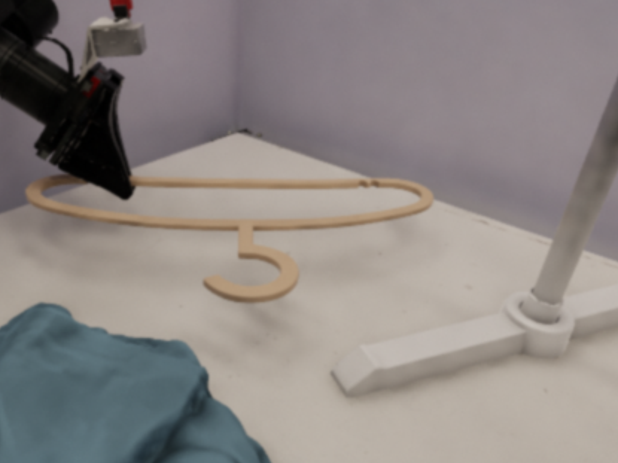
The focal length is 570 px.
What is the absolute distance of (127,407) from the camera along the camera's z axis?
0.278 m

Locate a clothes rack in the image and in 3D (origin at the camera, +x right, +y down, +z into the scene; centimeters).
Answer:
(550, 313), at (19.9, 6.8, 48.3)

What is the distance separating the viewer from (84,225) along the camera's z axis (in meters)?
0.636

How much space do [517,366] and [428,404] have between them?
95 mm

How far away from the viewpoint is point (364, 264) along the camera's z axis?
60.4 centimetres

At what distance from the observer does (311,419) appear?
0.413m

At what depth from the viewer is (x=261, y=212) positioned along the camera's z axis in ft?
2.272

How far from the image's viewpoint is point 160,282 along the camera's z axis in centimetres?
55.0

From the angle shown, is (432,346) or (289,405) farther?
(432,346)

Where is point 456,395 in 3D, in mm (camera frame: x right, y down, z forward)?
(113, 127, 446)

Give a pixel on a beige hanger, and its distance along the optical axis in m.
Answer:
(228,294), 0.431 m

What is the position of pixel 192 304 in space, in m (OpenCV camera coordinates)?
(-0.107, 0.068, 0.522)

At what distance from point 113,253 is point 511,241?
1.451 feet

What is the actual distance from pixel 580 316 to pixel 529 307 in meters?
0.052

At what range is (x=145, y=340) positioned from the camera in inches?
17.57

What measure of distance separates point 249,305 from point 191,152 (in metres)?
0.388

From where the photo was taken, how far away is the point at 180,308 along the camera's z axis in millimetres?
515

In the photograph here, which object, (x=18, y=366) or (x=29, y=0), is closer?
(x=18, y=366)
